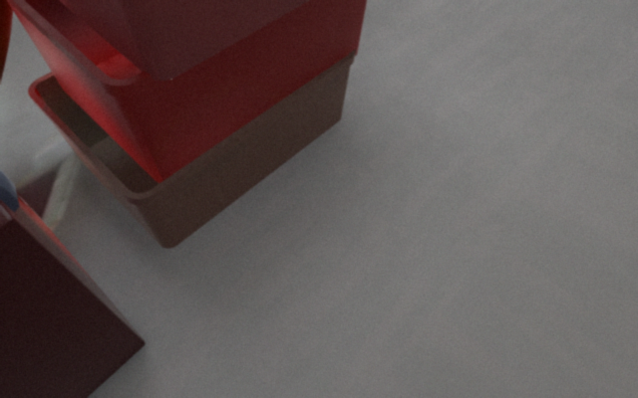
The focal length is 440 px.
The actual distance between the spot at [217, 193] and the basket at pixel [218, 181] is close to 24 mm.
The camera sees the basket at pixel [218, 181] at a depth of 568 mm.
The camera depth at the spot at [71, 306] is 370 mm.
Along the camera's viewing axis, the spot at [126, 141] is 483 mm out.
The distance from the camera to the spot at [8, 223] is 274 mm.
Straight-line distance, the spot at [271, 156] to the spot at [78, 317]: 327 mm.
From the viewpoint of this photo, the spot at [326, 129] is 713 mm away.
Looking at the spot at [78, 317] and the spot at [217, 193], the one further back is the spot at [217, 193].
